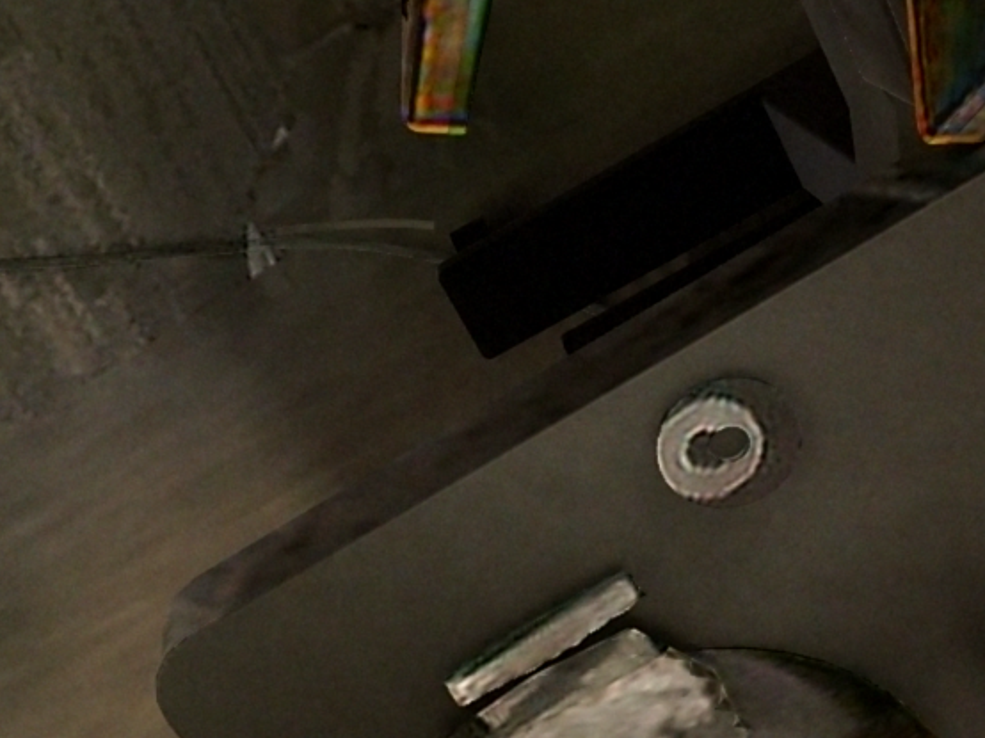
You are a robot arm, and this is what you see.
(1) Is the closest approach of the TCP's axis to the washer at pixel [706, 488] within 5 cm?
a) Yes
b) No
Solution: a)
(2) Please estimate how far the washer at pixel [706, 488] lies ahead of the gripper tips along its pointing axis.
a) 21.2 cm
b) 7.8 cm
c) 12.8 cm
Solution: c)
